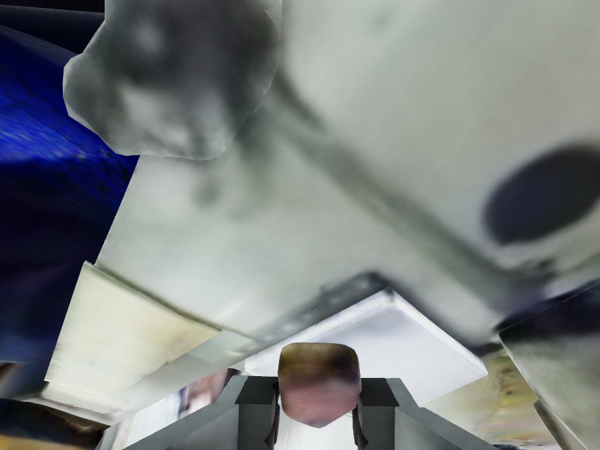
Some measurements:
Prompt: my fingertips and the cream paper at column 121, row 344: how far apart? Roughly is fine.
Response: 0.10 m away.

